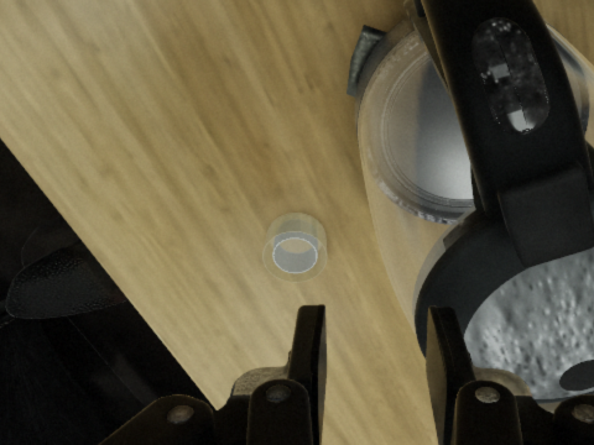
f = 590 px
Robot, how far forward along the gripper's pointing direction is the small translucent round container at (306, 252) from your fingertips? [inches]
The small translucent round container at (306, 252) lies ahead of the gripper tips, along the gripper axis, by 11.9 inches.
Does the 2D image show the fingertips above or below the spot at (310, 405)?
The fingertips appear above the spot at (310, 405) in the 2D image.
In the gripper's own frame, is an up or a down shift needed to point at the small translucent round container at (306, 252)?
In gripper coordinates, the vertical direction toward the small translucent round container at (306, 252) is down.
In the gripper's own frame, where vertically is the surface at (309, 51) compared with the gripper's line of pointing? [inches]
Viewed through the wrist-mounted camera, the surface at (309, 51) is displaced vertically from the gripper's boresight by 2.3 inches up.
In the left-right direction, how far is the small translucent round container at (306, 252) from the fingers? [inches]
The side-to-side move that centers the gripper on the small translucent round container at (306, 252) is 2.0 inches to the left.
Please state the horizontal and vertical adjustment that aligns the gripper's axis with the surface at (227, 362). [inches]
The alignment correction needed for the surface at (227, 362) in the end effector's frame is 5.2 inches to the left and 9.1 inches down.
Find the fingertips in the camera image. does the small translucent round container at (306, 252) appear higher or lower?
In the camera image, the small translucent round container at (306, 252) appears higher than the fingertips.
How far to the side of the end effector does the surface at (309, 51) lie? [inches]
The sideways correction needed to align the end effector with the surface at (309, 51) is 1.6 inches to the left.
